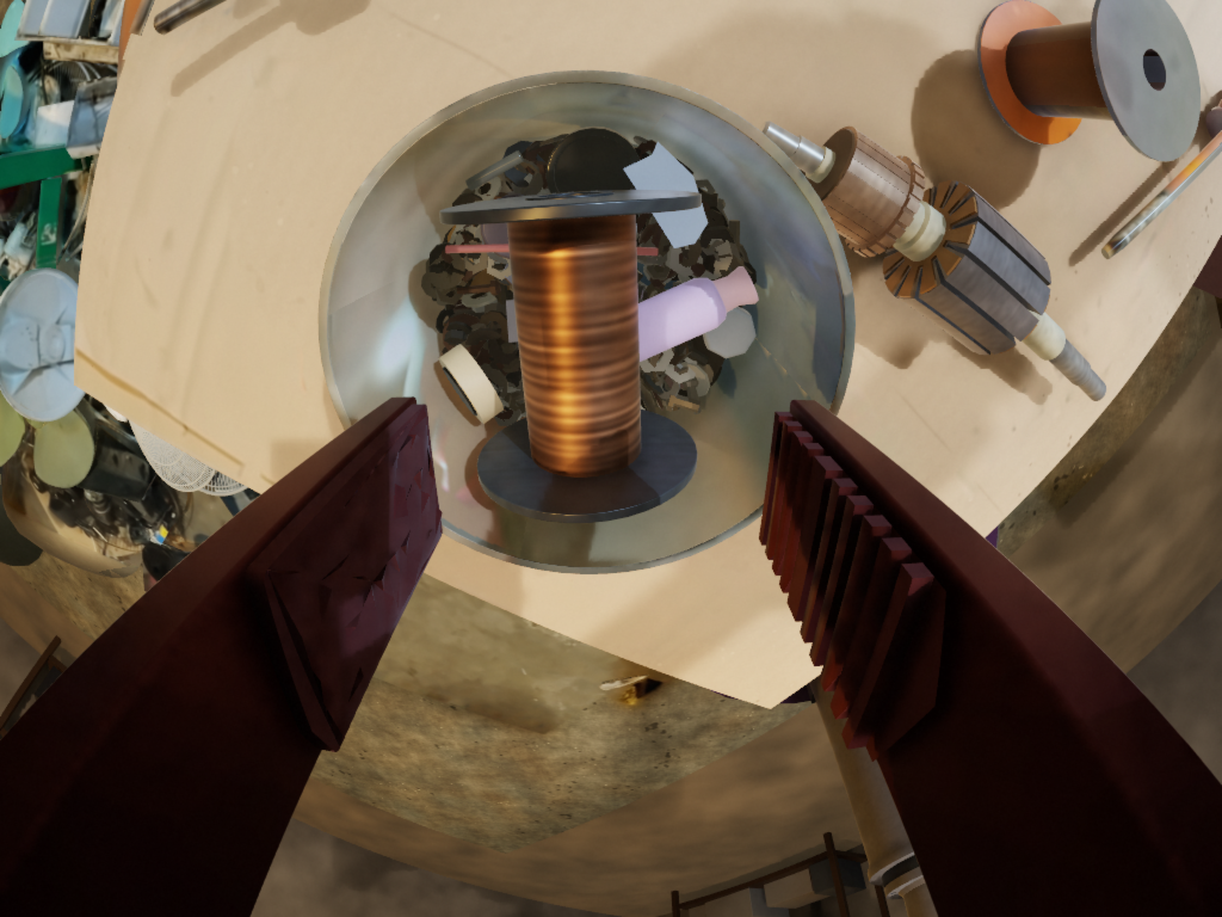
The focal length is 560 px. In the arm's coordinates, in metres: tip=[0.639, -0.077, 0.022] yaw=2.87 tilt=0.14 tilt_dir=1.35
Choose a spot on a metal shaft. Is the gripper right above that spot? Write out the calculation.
Metal shaft: at (185, 12)
Going straight down, the gripper lands at: (603, 365)
Gap right in the picture ≈ -0.133 m
Gap up in the picture ≈ 0.111 m
Picture right, in the arm's axes = (cos(yaw), sin(yaw)) = (cos(2.87), sin(2.87)) = (-0.963, 0.268)
Picture up, in the arm's axes = (-sin(yaw), cos(yaw)) = (-0.268, -0.963)
Move = gap right × picture right + gap up × picture up = -0.133 × (-0.963, 0.268) + 0.111 × (-0.268, -0.963) = (0.098, -0.143) m
Goal = tip + move = (0.639, -0.077) + (0.098, -0.143) = (0.737, -0.220) m
Distance to move = √(0.098² + (-0.143)²) = 0.173 m
Lined up (within 0.02 m)? 0.173 ≥ 0.02, so no
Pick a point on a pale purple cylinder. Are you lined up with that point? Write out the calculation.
Pale purple cylinder: at (704, 299)
Going straight down, the gripper lands at: (603, 365)
Gap right in the picture ≈ 0.025 m
Gap up in the picture ≈ 0.008 m
Picture right, in the arm's axes = (cos(yaw), sin(yaw)) = (cos(2.87), sin(2.87)) = (-0.963, 0.268)
Picture up, in the arm's axes = (-sin(yaw), cos(yaw)) = (-0.268, -0.963)
Move = gap right × picture right + gap up × picture up = 0.025 × (-0.963, 0.268) + 0.008 × (-0.268, -0.963) = (-0.026, -0.001) m
Goal = tip + move = (0.639, -0.077) + (-0.026, -0.001) = (0.613, -0.078) m
Distance to move = √((-0.026)² + (-0.001)²) = 0.026 m
Lined up (within 0.02 m)? 0.026 ≥ 0.02, so no
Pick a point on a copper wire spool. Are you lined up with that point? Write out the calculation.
Copper wire spool: at (579, 432)
Going straight down, the gripper lands at: (603, 365)
Gap right in the picture ≈ -0.005 m
Gap up in the picture ≈ -0.015 m
Picture right, in the arm's axes = (cos(yaw), sin(yaw)) = (cos(2.87), sin(2.87)) = (-0.963, 0.268)
Picture up, in the arm's axes = (-sin(yaw), cos(yaw)) = (-0.268, -0.963)
Move = gap right × picture right + gap up × picture up = -0.005 × (-0.963, 0.268) + (-0.015) × (-0.268, -0.963) = (0.009, 0.013) m
Goal = tip + move = (0.639, -0.077) + (0.009, 0.013) = (0.648, -0.064) m
Distance to move = √(0.009² + 0.013²) = 0.016 m
Lined up (within 0.02 m)? 0.016 < 0.02, so yes
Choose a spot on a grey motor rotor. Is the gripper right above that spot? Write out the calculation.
Grey motor rotor: at (950, 246)
Going straight down, the gripper lands at: (603, 365)
Gap right in the picture ≈ 0.105 m
Gap up in the picture ≈ 0.027 m
Picture right, in the arm's axes = (cos(yaw), sin(yaw)) = (cos(2.87), sin(2.87)) = (-0.963, 0.268)
Picture up, in the arm's axes = (-sin(yaw), cos(yaw)) = (-0.268, -0.963)
Move = gap right × picture right + gap up × picture up = 0.105 × (-0.963, 0.268) + 0.027 × (-0.268, -0.963) = (-0.108, 0.002) m
Goal = tip + move = (0.639, -0.077) + (-0.108, 0.002) = (0.531, -0.075) m
Distance to move = √((-0.108)² + 0.002²) = 0.108 m
Lined up (within 0.02 m)? 0.108 ≥ 0.02, so no
